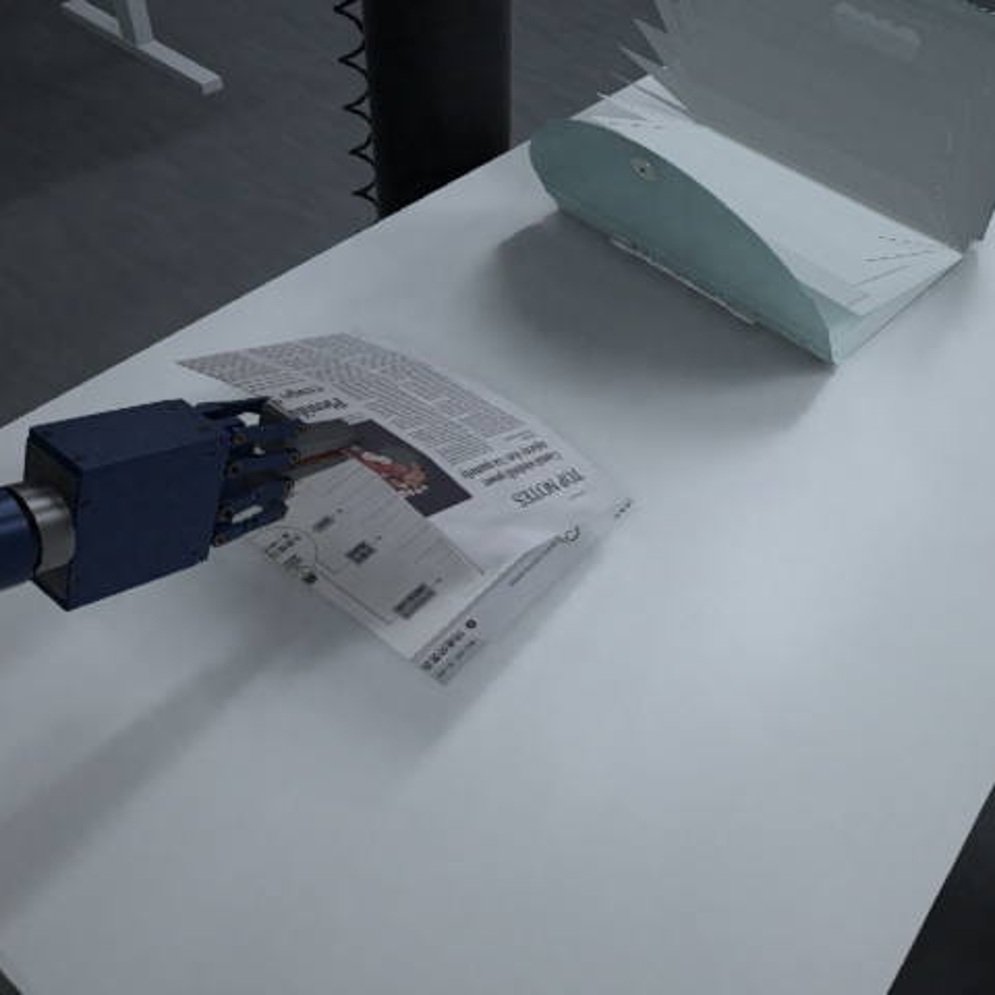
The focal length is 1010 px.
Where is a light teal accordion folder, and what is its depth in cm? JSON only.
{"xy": [857, 164], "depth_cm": 88.0}
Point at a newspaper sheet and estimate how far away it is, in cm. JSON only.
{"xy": [473, 484], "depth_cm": 64.5}
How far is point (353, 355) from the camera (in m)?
0.750
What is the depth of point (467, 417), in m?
0.710
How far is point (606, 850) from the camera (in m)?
0.583
